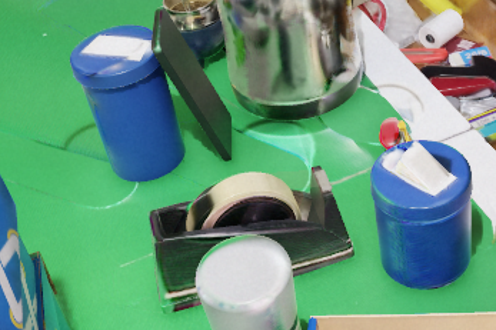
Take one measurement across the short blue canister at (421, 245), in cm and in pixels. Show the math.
Physical size ≈ 8.1 cm
Endpoints: (378, 247), (470, 243)
Size in pixels = √((470 − 378)² + (247 − 243)²) = 92 px
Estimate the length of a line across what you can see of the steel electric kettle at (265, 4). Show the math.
Physical size ≈ 14.8 cm
Endpoints: (217, 7), (352, 1)
Size in pixels = √((352 − 217)² + (7 − 1)²) = 135 px
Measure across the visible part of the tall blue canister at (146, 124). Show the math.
Physical size ≈ 8.1 cm
Endpoints: (100, 137), (176, 116)
Size in pixels = √((176 − 100)² + (137 − 116)²) = 79 px
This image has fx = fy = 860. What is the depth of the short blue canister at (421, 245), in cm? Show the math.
Depth = focal length × physical size / size in pixels = 860 × 8.1 / 92 = 75.7 cm
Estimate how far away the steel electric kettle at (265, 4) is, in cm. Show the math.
Depth = focal length × physical size / size in pixels = 860 × 14.8 / 135 = 94.3 cm
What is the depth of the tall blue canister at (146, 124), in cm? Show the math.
Depth = focal length × physical size / size in pixels = 860 × 8.1 / 79 = 88.2 cm
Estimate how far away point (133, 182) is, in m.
0.921
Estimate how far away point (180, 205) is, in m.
0.767
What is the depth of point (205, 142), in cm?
96.3
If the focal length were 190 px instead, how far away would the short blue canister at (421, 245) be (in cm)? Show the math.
Depth = focal length × physical size / size in pixels = 190 × 8.1 / 92 = 16.7 cm
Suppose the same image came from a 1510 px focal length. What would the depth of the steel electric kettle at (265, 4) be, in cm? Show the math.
Depth = focal length × physical size / size in pixels = 1510 × 14.8 / 135 = 165.5 cm
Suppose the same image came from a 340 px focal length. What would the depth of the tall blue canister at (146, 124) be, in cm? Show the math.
Depth = focal length × physical size / size in pixels = 340 × 8.1 / 79 = 34.9 cm
